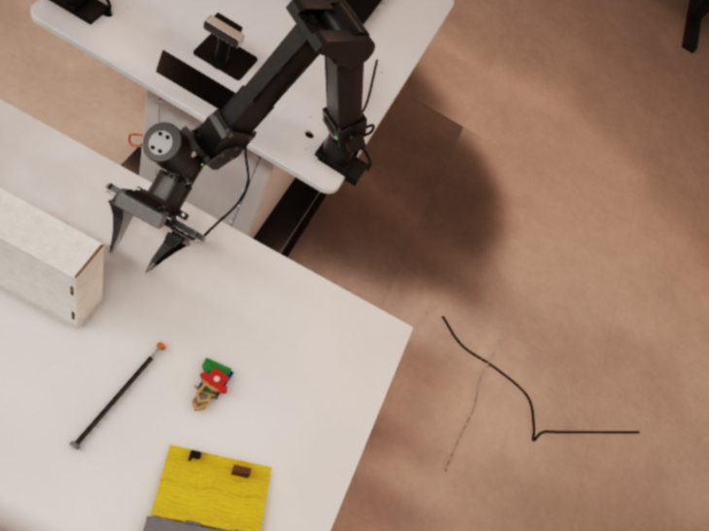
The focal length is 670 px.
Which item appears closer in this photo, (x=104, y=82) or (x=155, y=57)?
(x=155, y=57)

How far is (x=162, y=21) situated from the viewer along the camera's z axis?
140.4cm

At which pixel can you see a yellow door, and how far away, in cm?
(218, 489), 95.7 cm

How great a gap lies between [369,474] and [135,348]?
1.000m

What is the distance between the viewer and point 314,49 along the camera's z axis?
0.944 metres

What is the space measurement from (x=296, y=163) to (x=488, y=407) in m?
1.129

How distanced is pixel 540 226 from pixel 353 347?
160.6cm

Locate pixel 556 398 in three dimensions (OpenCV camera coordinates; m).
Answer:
(0.668, 0.439, 2.187)

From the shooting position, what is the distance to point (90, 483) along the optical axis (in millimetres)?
916

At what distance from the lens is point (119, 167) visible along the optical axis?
1193 millimetres

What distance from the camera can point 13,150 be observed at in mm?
1141

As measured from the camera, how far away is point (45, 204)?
3.642 feet

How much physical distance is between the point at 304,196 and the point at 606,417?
4.077 ft

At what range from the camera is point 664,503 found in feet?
6.945

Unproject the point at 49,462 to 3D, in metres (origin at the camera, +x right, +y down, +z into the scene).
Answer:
(-0.421, 0.273, 0.912)

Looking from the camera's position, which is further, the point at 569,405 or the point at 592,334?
the point at 592,334

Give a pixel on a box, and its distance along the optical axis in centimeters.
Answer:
(12, 246), 89.1 centimeters

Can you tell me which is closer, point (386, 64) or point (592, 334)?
point (386, 64)

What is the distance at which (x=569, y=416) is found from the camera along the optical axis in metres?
2.166
